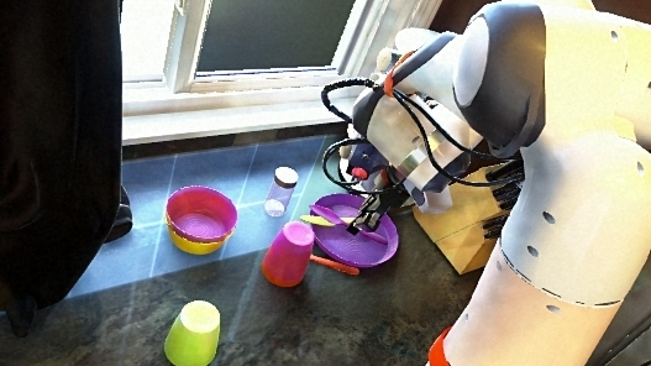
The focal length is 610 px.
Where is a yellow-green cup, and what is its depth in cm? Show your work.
Pixel: (193, 349)
Endpoints: (172, 325), (217, 345)
Apparent size = sqrt((217 - 172)**2 + (345 - 325)**2) = 49 px
Actual size ~ 7.1 cm
Distance = focal length * actual size / apparent size = 610 * 7.1 / 49 = 88.4 cm
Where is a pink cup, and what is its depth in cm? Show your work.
Pixel: (295, 245)
Endpoints: (280, 279), (299, 221)
Apparent size = sqrt((299 - 280)**2 + (279 - 221)**2) = 61 px
Actual size ~ 10.4 cm
Distance = focal length * actual size / apparent size = 610 * 10.4 / 61 = 104.0 cm
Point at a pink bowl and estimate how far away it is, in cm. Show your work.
Pixel: (195, 217)
Endpoints: (166, 203), (235, 226)
Apparent size = sqrt((235 - 166)**2 + (226 - 203)**2) = 73 px
Actual size ~ 11.9 cm
Distance = focal length * actual size / apparent size = 610 * 11.9 / 73 = 99.4 cm
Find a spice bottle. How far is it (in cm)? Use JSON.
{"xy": [272, 205], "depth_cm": 115.2}
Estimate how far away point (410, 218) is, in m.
1.316
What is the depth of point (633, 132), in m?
0.463
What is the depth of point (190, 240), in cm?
100.1
